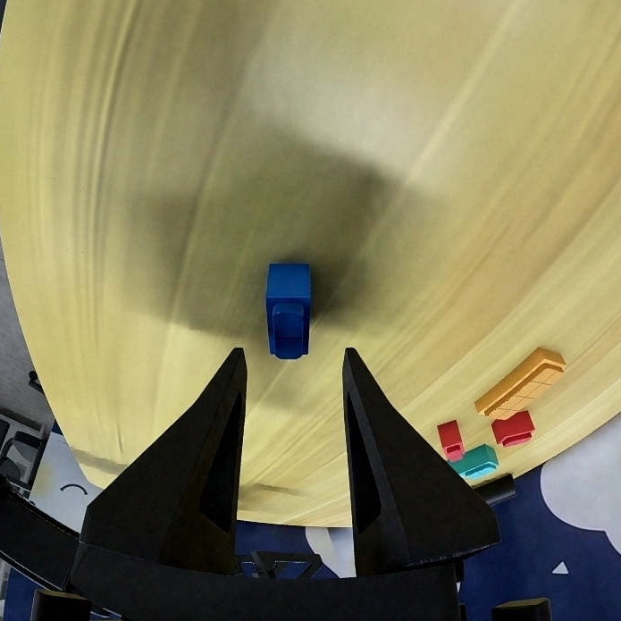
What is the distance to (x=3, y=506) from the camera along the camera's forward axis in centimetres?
19.5

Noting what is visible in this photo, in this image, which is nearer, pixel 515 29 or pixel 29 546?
pixel 515 29

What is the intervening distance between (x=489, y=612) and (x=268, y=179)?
2.125 feet

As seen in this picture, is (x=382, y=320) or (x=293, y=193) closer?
(x=293, y=193)

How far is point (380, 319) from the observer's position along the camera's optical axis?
0.493 ft

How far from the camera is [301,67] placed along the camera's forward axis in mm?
78

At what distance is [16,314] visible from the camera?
3.814 feet

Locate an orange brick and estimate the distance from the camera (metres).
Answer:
(493,402), 0.197 metres

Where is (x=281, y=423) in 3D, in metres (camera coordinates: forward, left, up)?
(0.220, 0.020, -0.077)

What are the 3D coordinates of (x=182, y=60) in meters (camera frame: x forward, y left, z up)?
(0.073, 0.037, 0.072)

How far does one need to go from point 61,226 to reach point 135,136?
0.055 m

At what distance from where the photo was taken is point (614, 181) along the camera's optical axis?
9.7 cm

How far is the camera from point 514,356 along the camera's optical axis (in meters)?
0.177

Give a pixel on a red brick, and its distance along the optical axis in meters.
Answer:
[450,429], 0.227 meters

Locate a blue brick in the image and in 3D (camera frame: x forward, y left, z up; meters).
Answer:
(294, 322), at (0.116, 0.006, -0.004)

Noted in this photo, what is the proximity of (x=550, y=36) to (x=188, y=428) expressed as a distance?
0.522 feet

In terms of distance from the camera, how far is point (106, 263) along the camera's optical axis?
0.123m

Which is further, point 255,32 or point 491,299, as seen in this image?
point 491,299

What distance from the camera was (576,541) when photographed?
27.5cm

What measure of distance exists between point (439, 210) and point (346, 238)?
3.6cm
